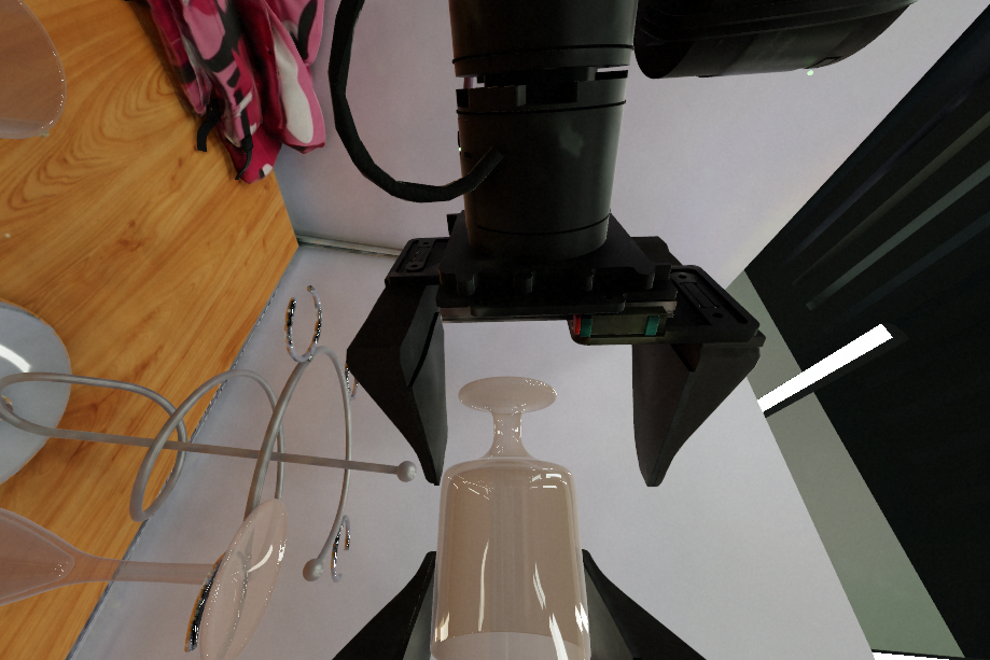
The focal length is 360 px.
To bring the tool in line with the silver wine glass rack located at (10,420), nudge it left.
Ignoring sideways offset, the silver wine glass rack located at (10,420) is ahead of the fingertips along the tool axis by 2 inches.
